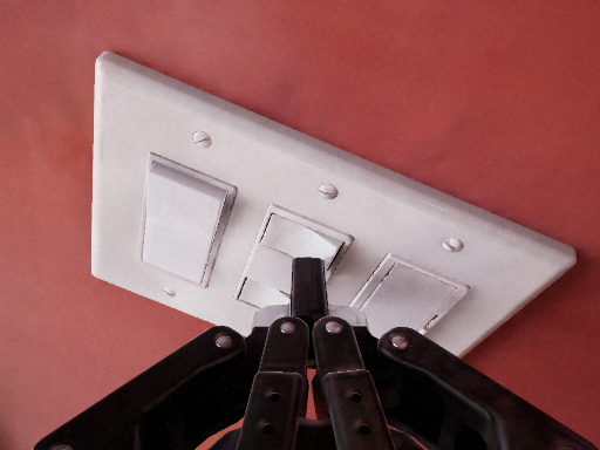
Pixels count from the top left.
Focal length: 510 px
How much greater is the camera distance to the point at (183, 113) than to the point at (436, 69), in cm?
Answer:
about 2 cm
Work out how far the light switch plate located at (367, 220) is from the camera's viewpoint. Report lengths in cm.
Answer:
about 18 cm
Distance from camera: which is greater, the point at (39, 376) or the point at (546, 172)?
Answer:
the point at (39, 376)
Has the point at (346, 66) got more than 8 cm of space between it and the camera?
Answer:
yes
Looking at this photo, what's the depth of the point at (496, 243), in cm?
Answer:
about 17 cm
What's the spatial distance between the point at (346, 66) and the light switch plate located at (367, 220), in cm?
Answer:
about 5 cm
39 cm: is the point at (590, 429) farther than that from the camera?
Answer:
no
